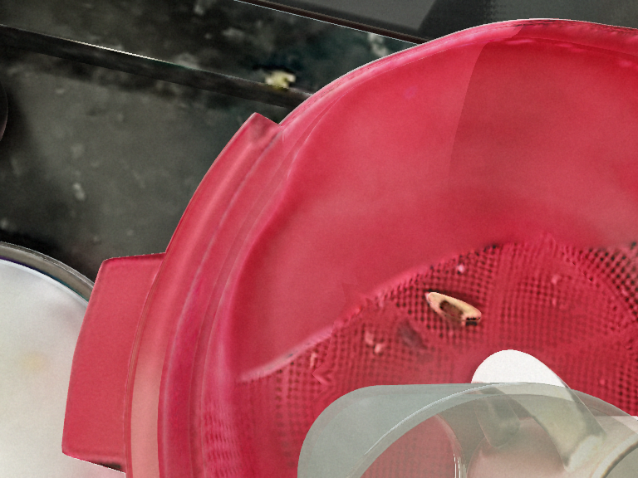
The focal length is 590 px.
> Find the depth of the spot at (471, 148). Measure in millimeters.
Close to 250 millimeters.
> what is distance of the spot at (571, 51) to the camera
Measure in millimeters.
206 millimeters or so.
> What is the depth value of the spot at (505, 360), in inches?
About 7.2 inches.
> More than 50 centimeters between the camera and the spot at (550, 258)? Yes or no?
No
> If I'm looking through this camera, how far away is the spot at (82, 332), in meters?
Looks like 0.149 meters.
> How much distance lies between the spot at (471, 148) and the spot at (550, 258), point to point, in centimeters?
Around 6.4 centimeters, point to point.
